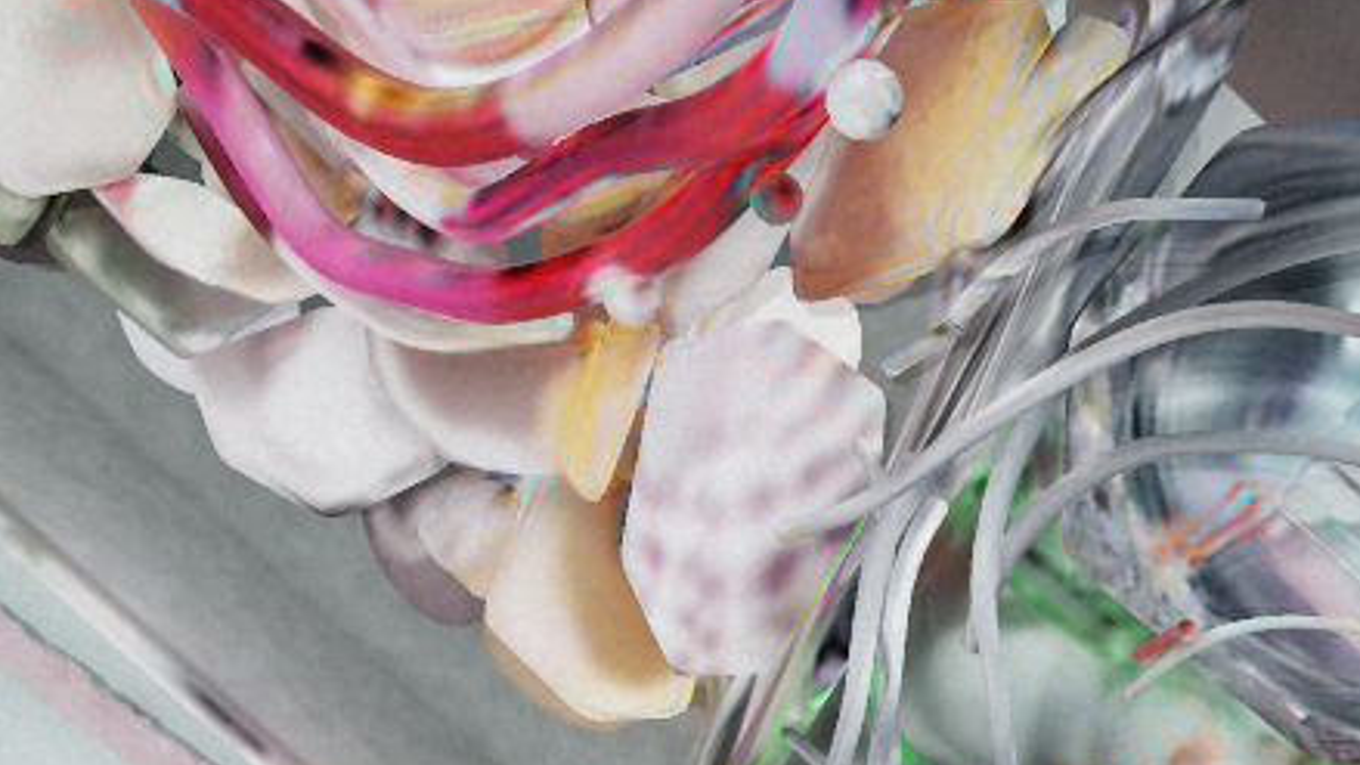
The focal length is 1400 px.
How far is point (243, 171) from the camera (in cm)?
20.7
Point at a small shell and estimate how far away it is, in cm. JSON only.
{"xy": [308, 397], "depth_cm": 22.6}
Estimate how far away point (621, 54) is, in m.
0.17
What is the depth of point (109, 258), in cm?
22.8
